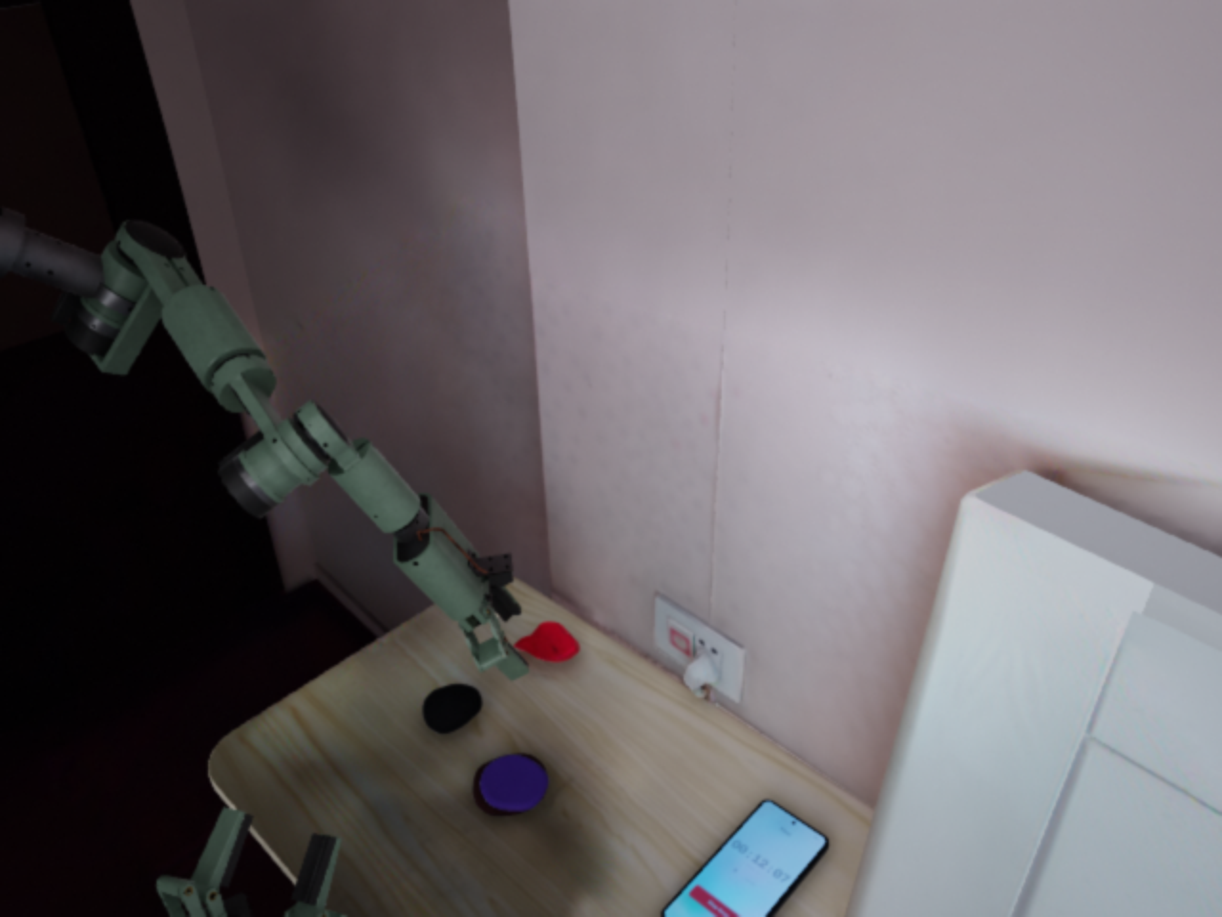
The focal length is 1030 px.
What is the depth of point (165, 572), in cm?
209.0
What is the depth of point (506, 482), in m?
1.464
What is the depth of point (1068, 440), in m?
0.690
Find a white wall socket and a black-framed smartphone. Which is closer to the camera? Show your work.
White wall socket: pixel (724, 652), depth ~ 104.5 cm
Black-framed smartphone: pixel (770, 862), depth ~ 92.8 cm
Compare the depths: 92.8 < 104.5
Closer: black-framed smartphone
